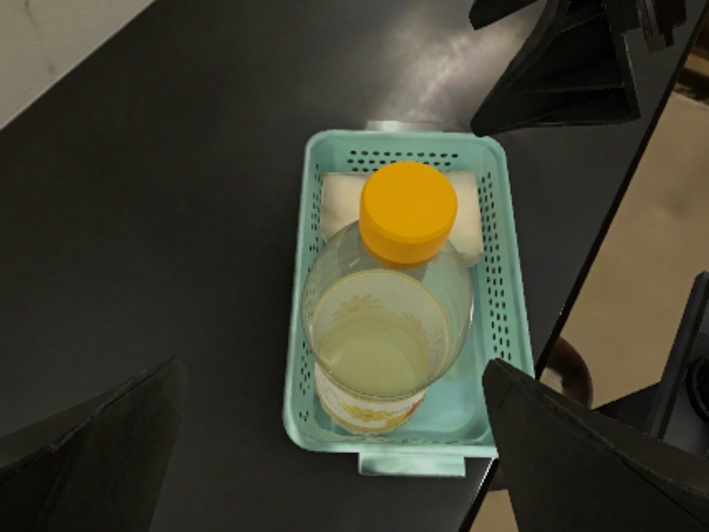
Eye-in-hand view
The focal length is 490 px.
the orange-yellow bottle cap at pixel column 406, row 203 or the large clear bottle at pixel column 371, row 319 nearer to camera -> The orange-yellow bottle cap.
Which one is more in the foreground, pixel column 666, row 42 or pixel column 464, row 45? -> Pixel column 666, row 42.
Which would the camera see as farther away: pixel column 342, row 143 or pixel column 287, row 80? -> Pixel column 287, row 80.
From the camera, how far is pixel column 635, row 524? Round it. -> Approximately 7 cm.
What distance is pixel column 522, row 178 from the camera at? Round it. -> Approximately 50 cm.
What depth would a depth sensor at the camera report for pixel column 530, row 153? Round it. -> Approximately 52 cm.
